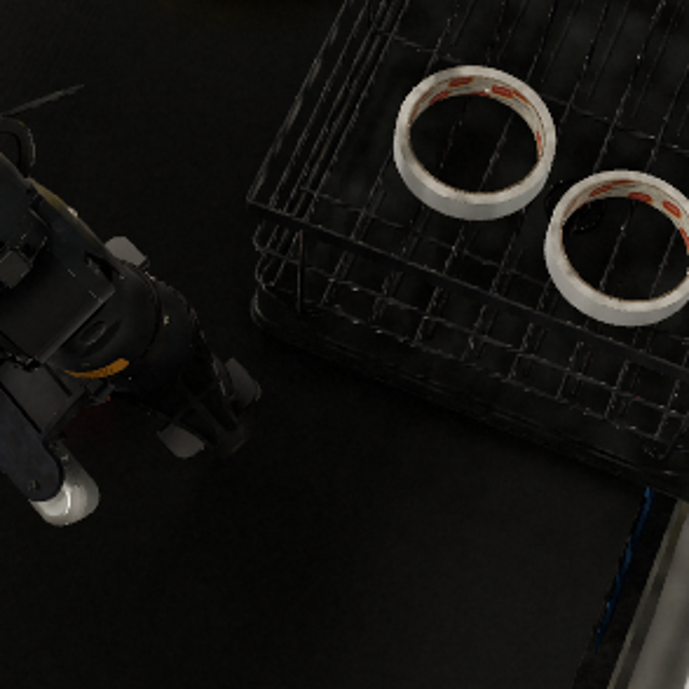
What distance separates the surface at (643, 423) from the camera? 4.4 feet
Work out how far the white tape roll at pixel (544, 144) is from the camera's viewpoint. 4.5 feet
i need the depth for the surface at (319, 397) 4.4 feet
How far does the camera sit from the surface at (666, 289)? 4.5 feet
